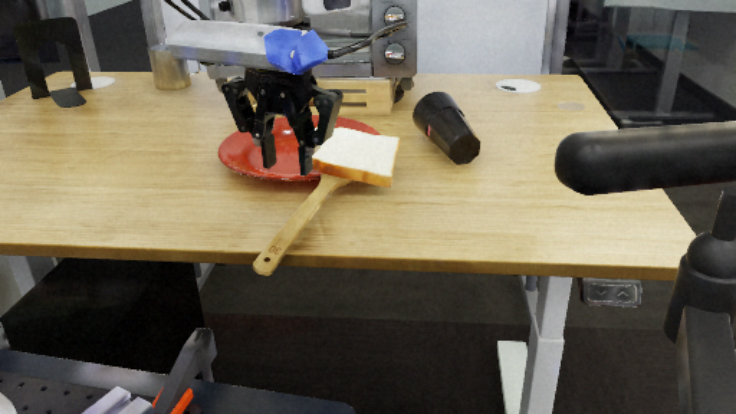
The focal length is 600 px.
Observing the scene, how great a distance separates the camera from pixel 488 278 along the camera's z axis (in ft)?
6.663

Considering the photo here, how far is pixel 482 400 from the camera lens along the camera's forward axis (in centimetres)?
154.2

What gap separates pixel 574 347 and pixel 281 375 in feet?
2.743

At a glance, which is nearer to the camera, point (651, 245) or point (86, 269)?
point (651, 245)

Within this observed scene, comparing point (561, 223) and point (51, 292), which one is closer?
point (561, 223)

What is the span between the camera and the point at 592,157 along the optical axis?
288mm

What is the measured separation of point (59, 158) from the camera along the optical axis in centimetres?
96.6

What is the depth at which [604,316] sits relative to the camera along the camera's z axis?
183.2cm

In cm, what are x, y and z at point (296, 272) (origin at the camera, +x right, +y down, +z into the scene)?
(-24.9, 22.9, 208.8)

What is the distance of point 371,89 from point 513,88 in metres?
0.329

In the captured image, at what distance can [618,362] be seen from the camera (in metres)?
1.652

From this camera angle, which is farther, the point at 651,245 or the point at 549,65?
the point at 549,65

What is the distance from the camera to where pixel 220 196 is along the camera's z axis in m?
0.837

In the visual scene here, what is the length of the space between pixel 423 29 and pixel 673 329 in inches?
49.73

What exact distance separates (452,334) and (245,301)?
2.218 ft

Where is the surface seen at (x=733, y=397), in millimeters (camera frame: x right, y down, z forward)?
(165, 86, 270)

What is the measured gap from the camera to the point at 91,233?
754 mm
